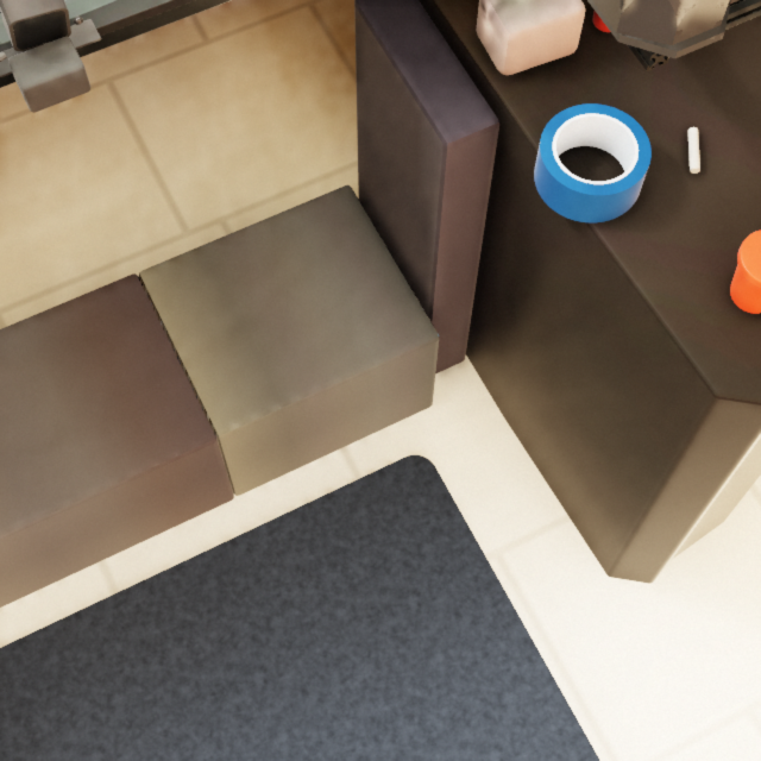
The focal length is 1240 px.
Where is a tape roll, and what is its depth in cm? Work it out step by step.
Pixel: (590, 200)
Edge pixels: (581, 222), (604, 104)
Size in the image = √((604 − 581)² + (222 − 104)²) = 120 px
Real size ≈ 11.2 cm
Depth = focal length × real size / size in the image = 1240 × 11.2 / 120 = 115.7 cm
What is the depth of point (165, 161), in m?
1.860
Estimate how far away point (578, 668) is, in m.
1.537
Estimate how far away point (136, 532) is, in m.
1.561
